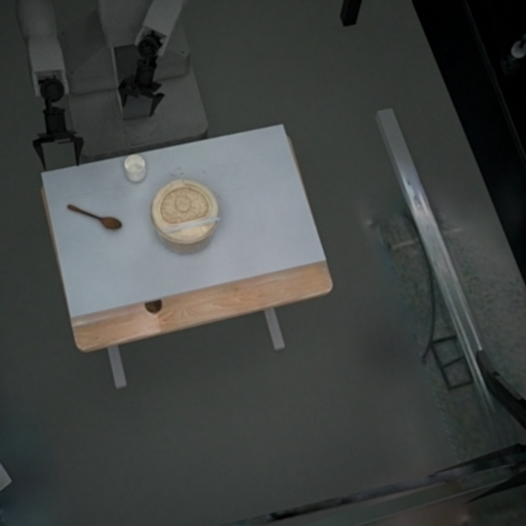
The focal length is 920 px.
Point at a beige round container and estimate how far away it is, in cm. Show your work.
Position in the image: (193, 241)
Edge pixels: (170, 182), (202, 247)
Size in the image = √((202 − 170)² + (247 − 182)²) = 72 px
Physical size ≈ 22.0 cm
Depth = focal length × physical size / size in the image = 920 × 22.0 / 72 = 281.1 cm
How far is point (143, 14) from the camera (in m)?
2.92
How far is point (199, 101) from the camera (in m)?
3.54
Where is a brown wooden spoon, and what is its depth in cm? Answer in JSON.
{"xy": [115, 222], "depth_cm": 284.8}
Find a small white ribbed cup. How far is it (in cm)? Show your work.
Position in the image: (134, 172)
Edge pixels: (133, 154), (136, 181)
Size in the image = √((136 − 133)² + (181 − 154)²) = 27 px
Physical size ≈ 8.6 cm
Depth = focal length × physical size / size in the image = 920 × 8.6 / 27 = 293.0 cm
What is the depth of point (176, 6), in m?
2.74
